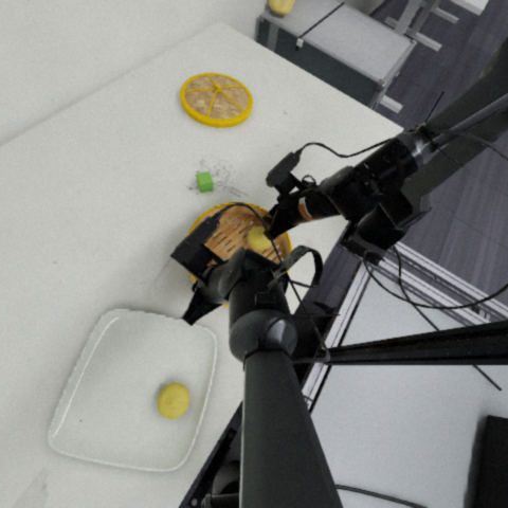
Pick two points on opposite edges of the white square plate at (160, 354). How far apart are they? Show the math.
True size ≈ 23.7 cm
Opposite edges: (71, 374), (205, 407)
Size in the image = √((205 - 71)² + (407 - 374)²) = 138 px
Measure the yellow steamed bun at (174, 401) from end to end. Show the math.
True size ≈ 5.5 cm
Opposite edges: (162, 389), (185, 412)
Size in the image = √((185 - 162)² + (412 - 389)²) = 33 px
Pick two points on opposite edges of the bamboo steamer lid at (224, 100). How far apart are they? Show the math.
True size ≈ 21.6 cm
Opposite edges: (179, 100), (252, 100)
Size in the image = 252 - 179 = 73 px
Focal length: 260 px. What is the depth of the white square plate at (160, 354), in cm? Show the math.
Depth = focal length · true size / size in the image = 260 · 23.7 / 138 = 44.7 cm
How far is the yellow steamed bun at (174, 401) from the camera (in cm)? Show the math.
Depth = focal length · true size / size in the image = 260 · 5.5 / 33 = 43.3 cm
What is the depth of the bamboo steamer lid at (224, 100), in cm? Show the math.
Depth = focal length · true size / size in the image = 260 · 21.6 / 73 = 76.9 cm
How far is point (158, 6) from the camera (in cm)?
73.5
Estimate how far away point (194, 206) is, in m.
0.629
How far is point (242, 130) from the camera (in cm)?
75.7
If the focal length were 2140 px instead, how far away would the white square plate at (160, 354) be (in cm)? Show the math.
Depth = focal length · true size / size in the image = 2140 · 23.7 / 138 = 367.5 cm
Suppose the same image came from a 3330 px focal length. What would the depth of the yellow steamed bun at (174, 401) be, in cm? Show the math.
Depth = focal length · true size / size in the image = 3330 · 5.5 / 33 = 555.0 cm
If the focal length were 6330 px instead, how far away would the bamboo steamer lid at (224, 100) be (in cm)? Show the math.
Depth = focal length · true size / size in the image = 6330 · 21.6 / 73 = 1873.0 cm
